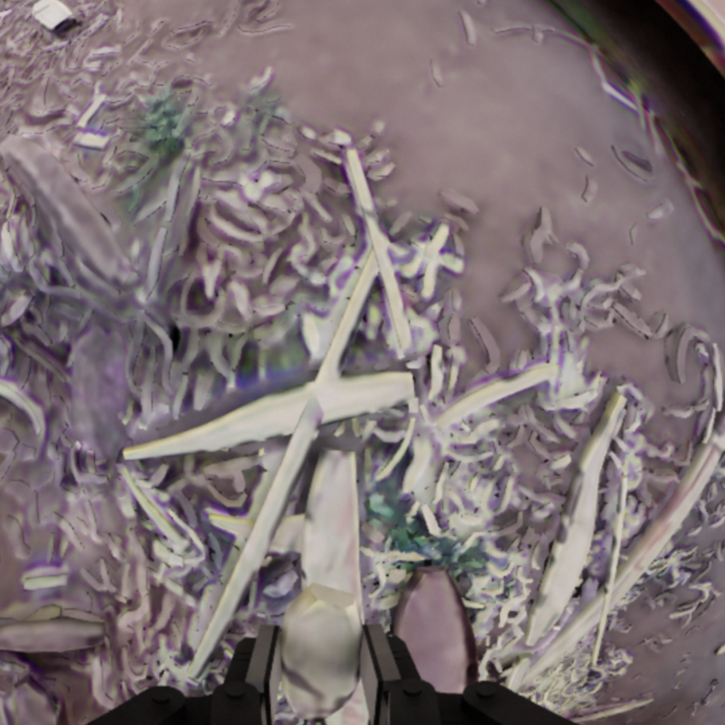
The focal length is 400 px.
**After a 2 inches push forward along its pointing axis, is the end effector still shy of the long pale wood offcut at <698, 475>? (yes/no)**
No.

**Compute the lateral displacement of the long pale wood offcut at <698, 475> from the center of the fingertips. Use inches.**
Right by 8 inches.

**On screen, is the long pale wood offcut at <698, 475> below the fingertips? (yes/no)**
No.

